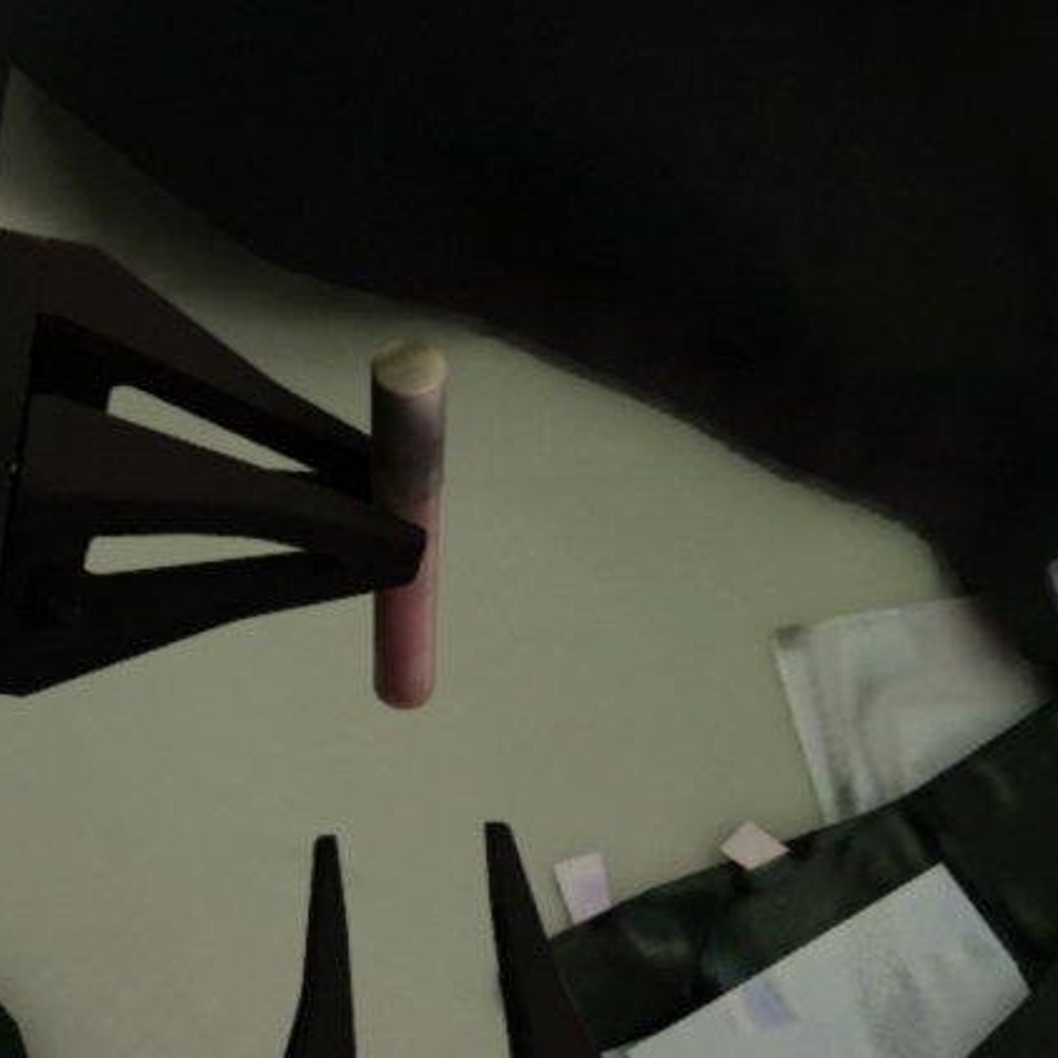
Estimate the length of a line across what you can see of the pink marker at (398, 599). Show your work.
Real span ≈ 1.2 cm
Edges: (373, 599), (436, 599)
Span in the image = 436 − 373 = 63 px
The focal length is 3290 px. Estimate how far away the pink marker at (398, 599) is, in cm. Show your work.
Depth = focal length × real span / span in the image = 3290 × 1.2 / 63 = 62.7 cm
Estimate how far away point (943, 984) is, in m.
0.817
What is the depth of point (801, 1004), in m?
0.815
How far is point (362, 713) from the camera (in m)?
0.869
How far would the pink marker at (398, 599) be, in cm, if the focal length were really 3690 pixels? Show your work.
Depth = focal length × real span / span in the image = 3690 × 1.2 / 63 = 70.3 cm
